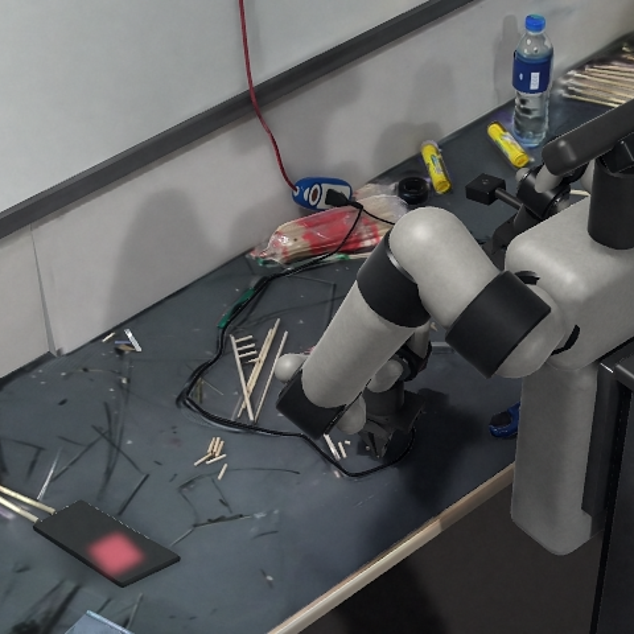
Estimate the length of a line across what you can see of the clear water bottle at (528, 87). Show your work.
Actual span ≈ 6.0 cm
Endpoints: (513, 87), (550, 87)
Span in pixels = 550 - 513 = 37 px
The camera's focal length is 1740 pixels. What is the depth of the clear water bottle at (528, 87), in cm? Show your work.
Depth = focal length · actual span / span in pixels = 1740 · 6.0 / 37 = 282.2 cm
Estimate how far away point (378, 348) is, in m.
1.782
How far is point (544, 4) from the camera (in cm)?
294.1
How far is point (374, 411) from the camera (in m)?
2.260
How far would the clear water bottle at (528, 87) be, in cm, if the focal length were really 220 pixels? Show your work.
Depth = focal length · actual span / span in pixels = 220 · 6.0 / 37 = 35.7 cm
